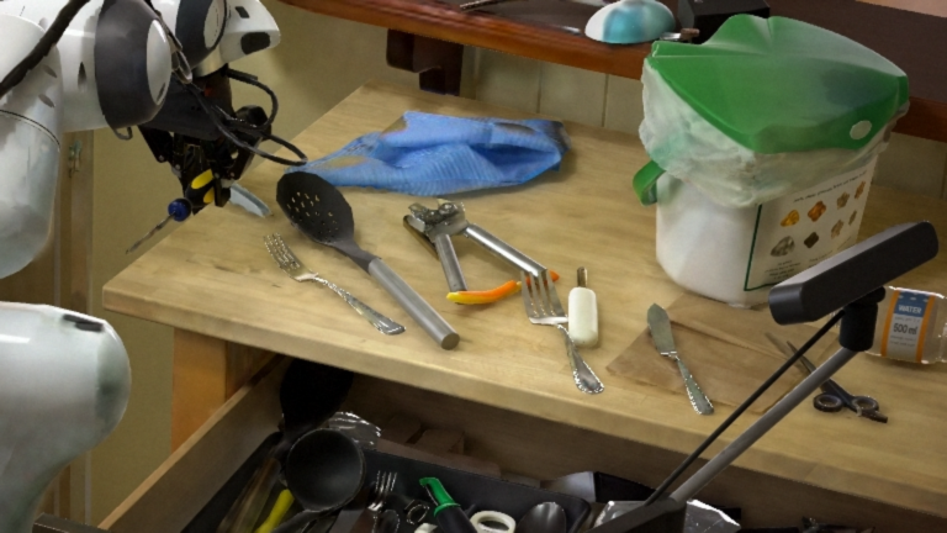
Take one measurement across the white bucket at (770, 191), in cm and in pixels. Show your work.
Real size ≈ 31.1 cm
Edges: (694, 292), (801, 20)
Size in pixels = √((801 − 694)² + (292 − 20)²) = 292 px
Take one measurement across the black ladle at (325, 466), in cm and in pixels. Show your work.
Real size ≈ 9.7 cm
Edges: (314, 520), (334, 429)
Size in pixels = √((334 − 314)² + (520 − 429)²) = 93 px
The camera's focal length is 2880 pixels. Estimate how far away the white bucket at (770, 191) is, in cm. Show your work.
Distance = focal length × real size / size in pixels = 2880 × 31.1 / 292 = 306.7 cm
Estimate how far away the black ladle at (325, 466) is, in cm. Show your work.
Distance = focal length × real size / size in pixels = 2880 × 9.7 / 93 = 300.4 cm
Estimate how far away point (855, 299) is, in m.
2.086
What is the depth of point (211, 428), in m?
2.816
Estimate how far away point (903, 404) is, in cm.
274.8
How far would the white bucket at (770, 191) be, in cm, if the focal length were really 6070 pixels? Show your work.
Distance = focal length × real size / size in pixels = 6070 × 31.1 / 292 = 646.5 cm
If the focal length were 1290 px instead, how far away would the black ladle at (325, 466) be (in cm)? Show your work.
Distance = focal length × real size / size in pixels = 1290 × 9.7 / 93 = 134.5 cm
